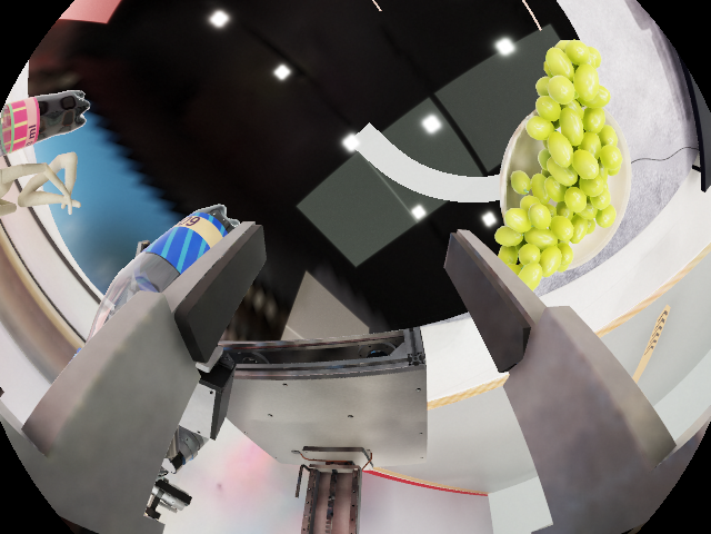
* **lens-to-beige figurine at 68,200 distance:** 24.2 cm
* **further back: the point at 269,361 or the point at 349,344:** the point at 269,361
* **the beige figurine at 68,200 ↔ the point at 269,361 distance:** 56.2 cm
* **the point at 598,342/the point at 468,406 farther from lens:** the point at 468,406
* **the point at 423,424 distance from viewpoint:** 50.6 cm
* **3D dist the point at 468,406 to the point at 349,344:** 102.5 cm
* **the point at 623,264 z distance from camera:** 68.2 cm
